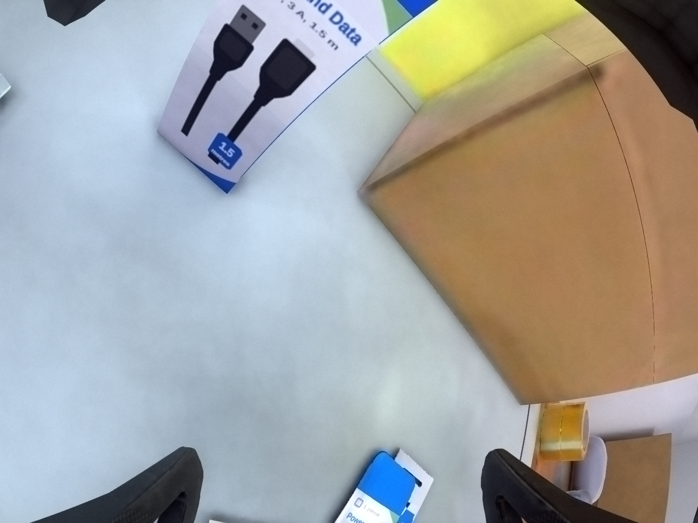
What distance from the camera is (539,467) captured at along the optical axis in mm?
416

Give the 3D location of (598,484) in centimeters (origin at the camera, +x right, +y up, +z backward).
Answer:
(60.9, -54.5, -48.6)

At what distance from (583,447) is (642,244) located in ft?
1.518

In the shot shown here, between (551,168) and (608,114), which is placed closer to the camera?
(608,114)

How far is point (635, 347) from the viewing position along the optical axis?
0.244 metres

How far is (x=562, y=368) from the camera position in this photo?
0.312 metres

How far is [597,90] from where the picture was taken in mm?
136

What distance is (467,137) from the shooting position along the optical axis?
0.654 ft

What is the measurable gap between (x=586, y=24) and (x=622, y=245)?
0.221 meters

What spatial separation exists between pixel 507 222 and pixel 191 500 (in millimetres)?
255

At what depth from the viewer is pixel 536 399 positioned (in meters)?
0.377

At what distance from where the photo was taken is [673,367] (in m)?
0.231

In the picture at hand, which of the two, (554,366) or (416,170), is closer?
(416,170)

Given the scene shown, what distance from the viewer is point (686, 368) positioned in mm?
221

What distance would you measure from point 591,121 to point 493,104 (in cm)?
7.2

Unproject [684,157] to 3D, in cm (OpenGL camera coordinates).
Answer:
(22.6, 7.0, -12.5)
